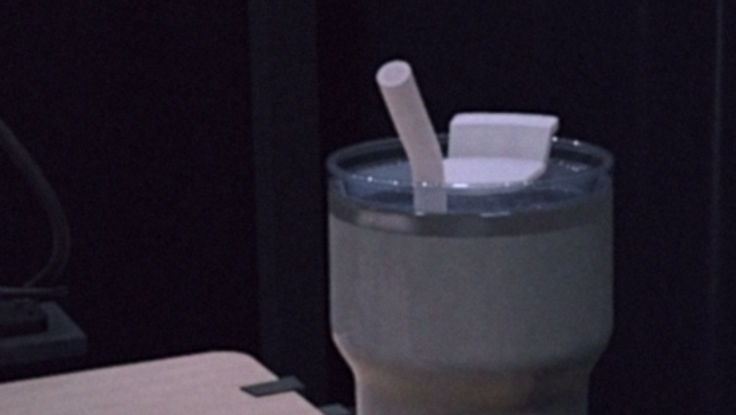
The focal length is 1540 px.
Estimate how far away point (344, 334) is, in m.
0.531
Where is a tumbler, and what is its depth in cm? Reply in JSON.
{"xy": [468, 295], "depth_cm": 49.9}
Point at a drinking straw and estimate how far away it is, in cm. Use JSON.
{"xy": [408, 97], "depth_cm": 48.2}
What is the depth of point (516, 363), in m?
0.504
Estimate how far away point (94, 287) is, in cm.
246.5
